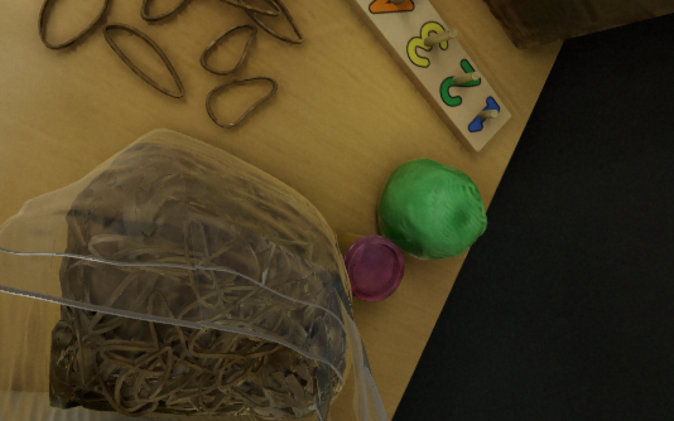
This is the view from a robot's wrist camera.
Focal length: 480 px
distance camera to the green ball @ 449,212: 344 mm
distance camera to the wooden peg board @ 446,88: 398 mm
distance camera to the point at 19,199: 292 mm
